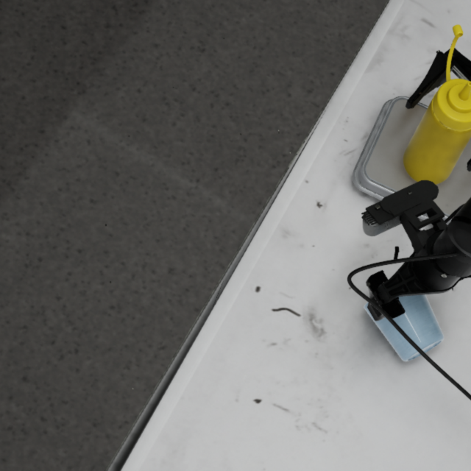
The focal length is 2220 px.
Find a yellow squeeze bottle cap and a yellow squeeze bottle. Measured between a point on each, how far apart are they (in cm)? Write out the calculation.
Yellow squeeze bottle cap: pixel (460, 106), depth: about 260.8 cm
Yellow squeeze bottle: pixel (422, 154), depth: about 269.7 cm
Gap across the image: about 6.8 cm
Depth gap = 269.7 - 260.8 = 8.9 cm
Distance = sqrt(gap across the image^2 + depth gap^2) = sqrt(6.8^2 + 8.9^2) = 11.2 cm
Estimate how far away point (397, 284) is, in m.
2.523
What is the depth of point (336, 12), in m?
2.765
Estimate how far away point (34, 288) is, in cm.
251.0
